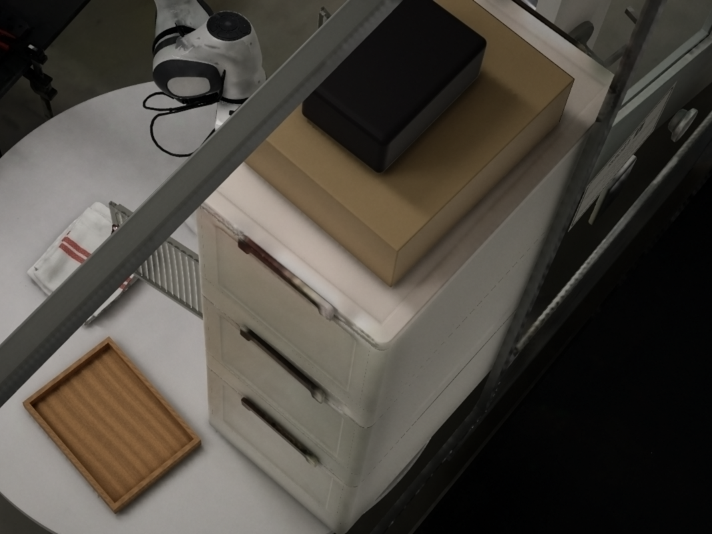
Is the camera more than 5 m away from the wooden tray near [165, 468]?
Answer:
no
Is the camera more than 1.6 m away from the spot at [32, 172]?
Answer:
yes
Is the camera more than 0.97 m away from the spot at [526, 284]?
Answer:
yes
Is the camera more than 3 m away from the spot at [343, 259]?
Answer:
no
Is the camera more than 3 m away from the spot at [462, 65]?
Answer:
no
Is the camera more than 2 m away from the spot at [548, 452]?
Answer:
yes
